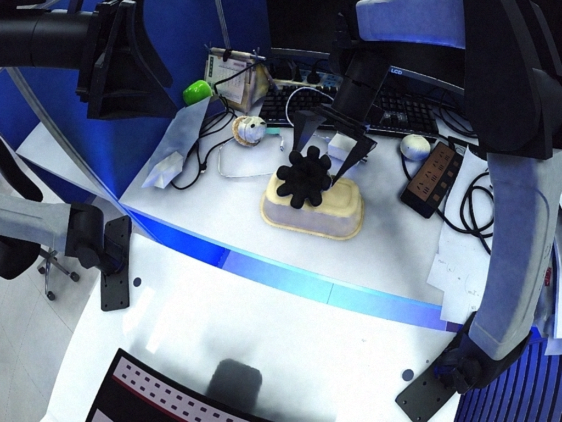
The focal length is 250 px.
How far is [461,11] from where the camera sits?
10.5cm

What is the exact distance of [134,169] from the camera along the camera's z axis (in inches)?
20.87

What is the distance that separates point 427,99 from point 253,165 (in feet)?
1.73

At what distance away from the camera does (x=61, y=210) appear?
10.87 inches

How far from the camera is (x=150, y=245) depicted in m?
0.43

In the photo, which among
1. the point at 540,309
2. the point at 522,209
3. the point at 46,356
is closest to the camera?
the point at 522,209

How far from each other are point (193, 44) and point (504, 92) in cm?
72.1

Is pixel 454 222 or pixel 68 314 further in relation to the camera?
pixel 68 314

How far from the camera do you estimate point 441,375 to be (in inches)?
9.76

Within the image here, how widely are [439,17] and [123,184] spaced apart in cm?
63.7

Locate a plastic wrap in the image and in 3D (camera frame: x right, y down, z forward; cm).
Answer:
(174, 148), at (-24.3, -14.2, 52.2)

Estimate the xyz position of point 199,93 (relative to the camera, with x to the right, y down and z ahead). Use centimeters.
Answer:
(-21.4, -30.7, 58.0)

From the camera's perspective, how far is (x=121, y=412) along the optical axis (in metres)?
0.21

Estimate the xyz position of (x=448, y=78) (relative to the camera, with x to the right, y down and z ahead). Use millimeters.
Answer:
(362, -287, 400)

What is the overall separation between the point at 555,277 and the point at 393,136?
490 millimetres

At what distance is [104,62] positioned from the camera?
12.7cm

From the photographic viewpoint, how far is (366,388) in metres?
0.27

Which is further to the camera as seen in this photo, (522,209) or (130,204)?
(130,204)
